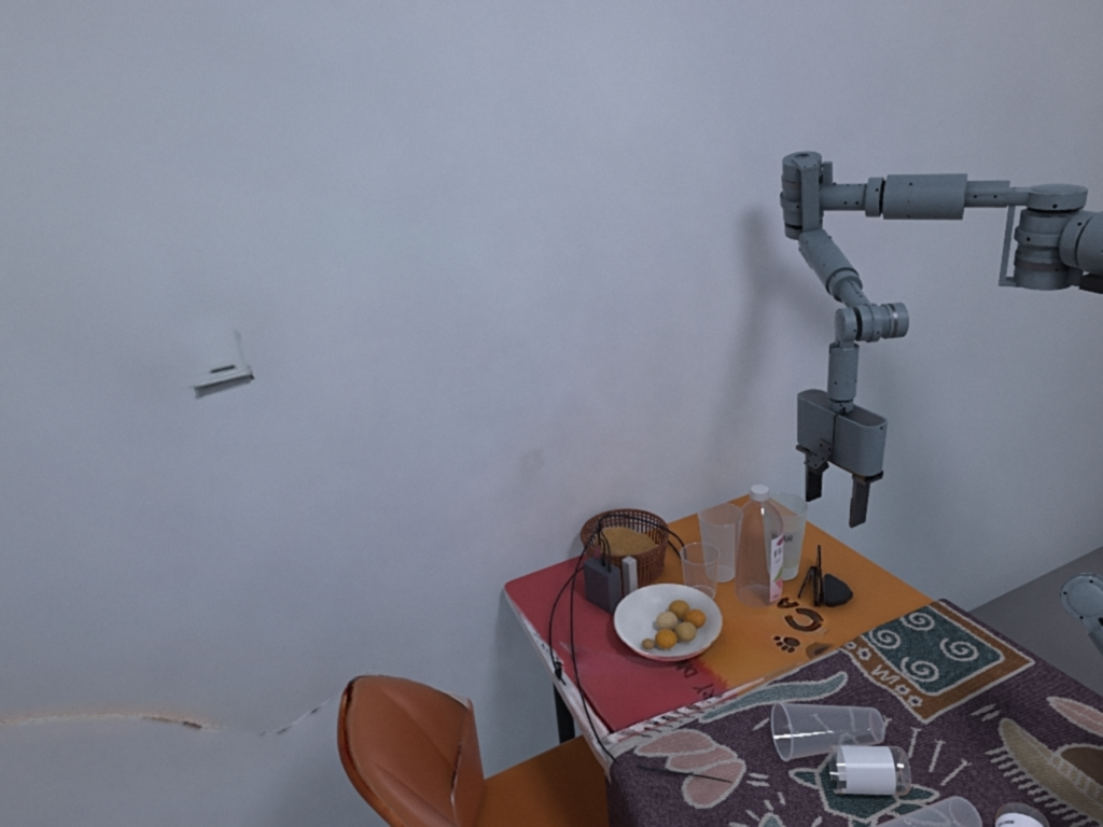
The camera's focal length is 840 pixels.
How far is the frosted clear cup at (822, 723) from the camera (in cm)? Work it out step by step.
Actual size ≈ 15.3 cm
Endpoints: (772, 733), (879, 713)
Size in the image = √((879 − 772)² + (733 − 713)²) = 109 px
Distance = focal length × actual size ÷ size in the image = 840 × 15.3 ÷ 109 = 117.9 cm
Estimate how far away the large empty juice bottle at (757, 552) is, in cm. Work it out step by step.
Actual size ≈ 8.3 cm
Endpoints: (734, 552), (783, 552)
Size in the image = 783 − 734 = 49 px
Distance = focal length × actual size ÷ size in the image = 840 × 8.3 ÷ 49 = 142.3 cm
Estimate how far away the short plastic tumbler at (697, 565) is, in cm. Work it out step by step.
Actual size ≈ 8.7 cm
Endpoints: (696, 588), (700, 542)
Size in the image = √((700 − 696)² + (588 − 542)²) = 46 px
Distance = focal length × actual size ÷ size in the image = 840 × 8.7 ÷ 46 = 158.9 cm
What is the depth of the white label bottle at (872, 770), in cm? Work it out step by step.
Actual size ≈ 10.9 cm
Endpoints: (829, 769), (910, 771)
Size in the image = √((910 − 829)² + (771 − 769)²) = 81 px
Distance = focal length × actual size ÷ size in the image = 840 × 10.9 ÷ 81 = 113.0 cm
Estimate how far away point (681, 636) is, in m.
1.43
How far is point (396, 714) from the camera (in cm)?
126.0
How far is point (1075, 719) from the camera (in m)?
1.21
